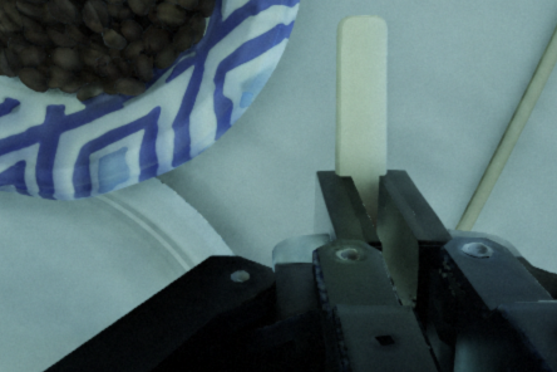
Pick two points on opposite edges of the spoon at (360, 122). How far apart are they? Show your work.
Physical size: about 1.1 cm
Opposite edges: (336, 122), (386, 123)
Size in pixels = sqrt((386 - 336)^2 + (123 - 122)^2) = 50 px
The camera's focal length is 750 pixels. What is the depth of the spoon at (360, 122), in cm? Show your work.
Distance from the camera = focal length * physical size / size in pixels = 750 * 1.1 / 50 = 16.5 cm
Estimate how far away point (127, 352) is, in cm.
9.8
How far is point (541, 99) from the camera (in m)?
0.264
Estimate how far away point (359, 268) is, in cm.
11.8
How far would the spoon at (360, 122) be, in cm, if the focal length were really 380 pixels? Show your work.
Distance from the camera = focal length * physical size / size in pixels = 380 * 1.1 / 50 = 8.4 cm
